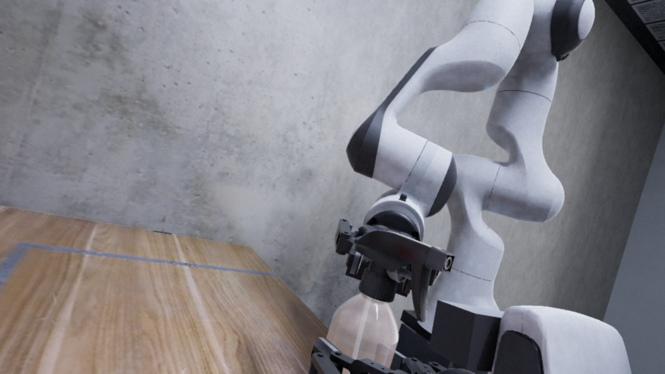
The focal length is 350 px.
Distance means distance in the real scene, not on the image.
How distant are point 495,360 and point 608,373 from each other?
0.159ft

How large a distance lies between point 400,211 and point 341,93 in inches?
29.28

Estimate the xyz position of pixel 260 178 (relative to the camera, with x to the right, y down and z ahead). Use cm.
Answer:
(-21.3, -2.6, 103.0)

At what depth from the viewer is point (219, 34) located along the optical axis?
916 millimetres

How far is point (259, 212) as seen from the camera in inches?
41.14

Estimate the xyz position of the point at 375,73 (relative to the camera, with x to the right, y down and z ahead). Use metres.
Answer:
(0.142, -0.379, 1.172)

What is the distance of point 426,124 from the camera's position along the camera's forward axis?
51.95 inches

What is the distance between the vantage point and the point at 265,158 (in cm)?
102.8

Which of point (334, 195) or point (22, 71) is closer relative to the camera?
point (22, 71)

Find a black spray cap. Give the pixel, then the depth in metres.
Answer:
(395,250), 0.293 metres

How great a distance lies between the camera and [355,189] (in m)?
1.205

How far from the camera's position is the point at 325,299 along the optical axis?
1213 millimetres

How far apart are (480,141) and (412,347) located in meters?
1.017

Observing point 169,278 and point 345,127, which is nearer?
point 169,278

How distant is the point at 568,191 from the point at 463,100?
984 mm

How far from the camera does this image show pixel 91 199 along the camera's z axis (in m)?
0.832

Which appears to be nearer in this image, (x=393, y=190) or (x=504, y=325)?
(x=504, y=325)

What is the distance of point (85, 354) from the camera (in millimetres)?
378
